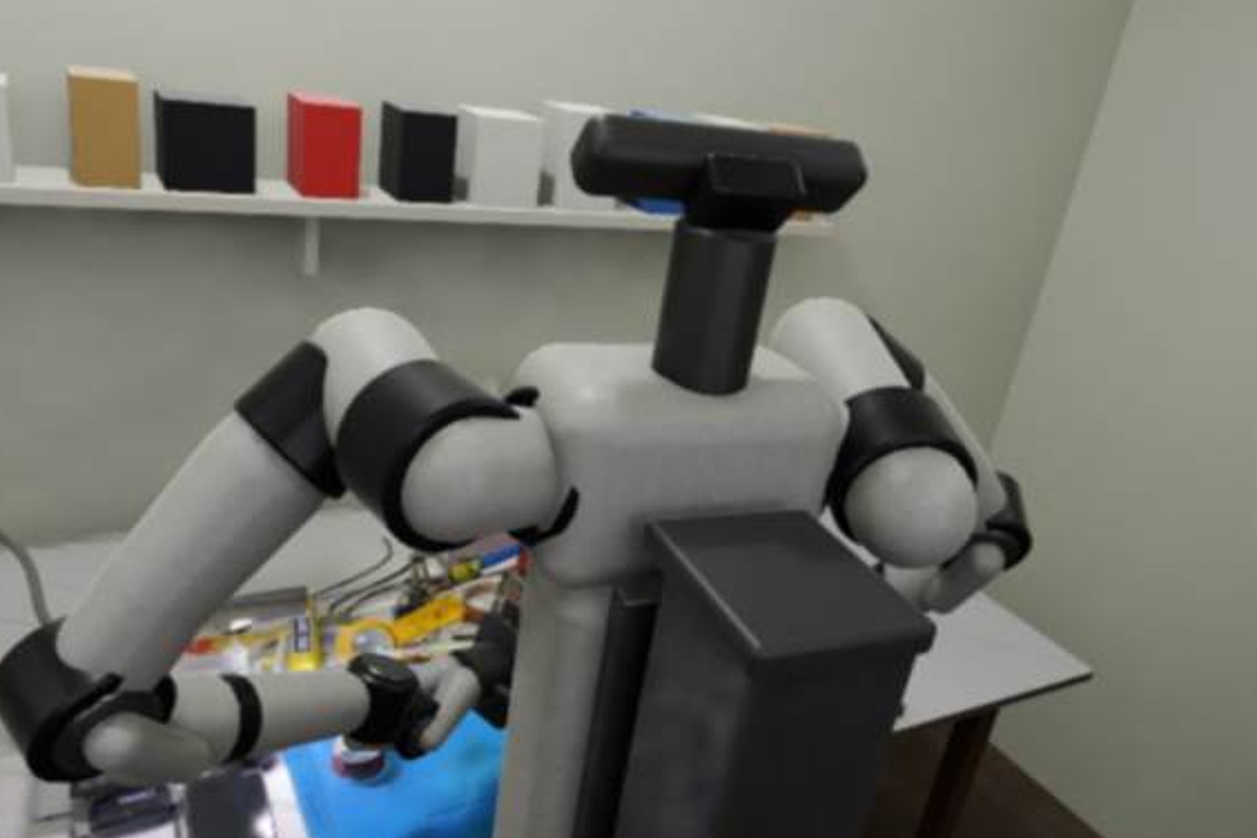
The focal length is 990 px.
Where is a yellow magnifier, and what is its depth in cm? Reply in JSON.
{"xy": [364, 638], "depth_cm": 119.9}
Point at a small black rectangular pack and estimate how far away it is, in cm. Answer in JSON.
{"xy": [143, 803], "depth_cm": 95.5}
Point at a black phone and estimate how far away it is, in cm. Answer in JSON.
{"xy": [239, 832], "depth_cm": 94.9}
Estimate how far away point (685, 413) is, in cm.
56.6
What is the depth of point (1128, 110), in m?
1.996
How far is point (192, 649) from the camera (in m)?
1.205
